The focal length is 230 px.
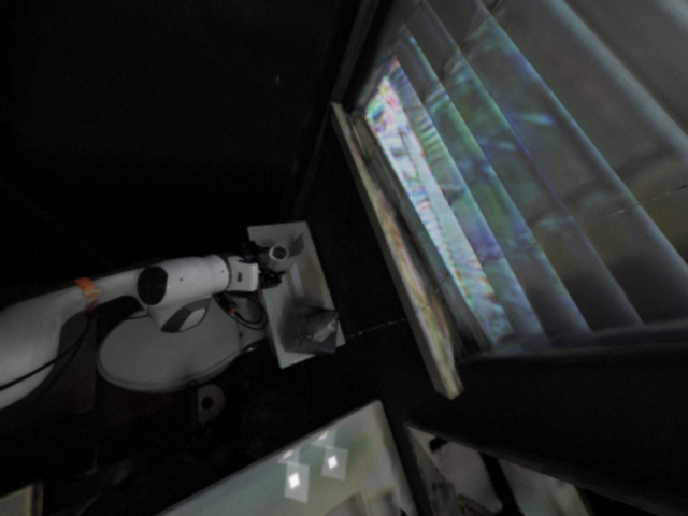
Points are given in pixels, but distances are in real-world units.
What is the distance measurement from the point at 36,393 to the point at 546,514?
1700mm

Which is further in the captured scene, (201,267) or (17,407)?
(17,407)

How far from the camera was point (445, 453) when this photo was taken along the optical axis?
413 mm

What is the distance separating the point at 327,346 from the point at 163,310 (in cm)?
36.3

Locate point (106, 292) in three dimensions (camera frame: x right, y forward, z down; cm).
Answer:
(-44.9, 43.6, 6.6)

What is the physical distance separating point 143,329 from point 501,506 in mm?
1122

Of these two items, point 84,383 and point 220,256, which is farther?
point 84,383

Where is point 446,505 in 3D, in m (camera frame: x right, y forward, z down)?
(0.192, 0.431, 0.464)

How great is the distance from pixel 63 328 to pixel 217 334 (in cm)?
79.9

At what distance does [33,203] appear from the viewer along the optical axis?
118.2 cm

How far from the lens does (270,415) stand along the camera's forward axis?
3.718 ft

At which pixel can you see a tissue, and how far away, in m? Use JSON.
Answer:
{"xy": [323, 326], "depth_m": 0.529}

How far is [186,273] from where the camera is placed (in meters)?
0.426

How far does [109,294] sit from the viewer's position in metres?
0.442

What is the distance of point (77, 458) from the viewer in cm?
84.4

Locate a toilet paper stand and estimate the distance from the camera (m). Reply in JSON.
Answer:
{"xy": [194, 426], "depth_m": 0.657}

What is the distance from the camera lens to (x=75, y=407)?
98.9 centimetres

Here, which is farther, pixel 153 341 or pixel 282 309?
pixel 153 341

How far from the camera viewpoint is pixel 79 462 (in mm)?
841
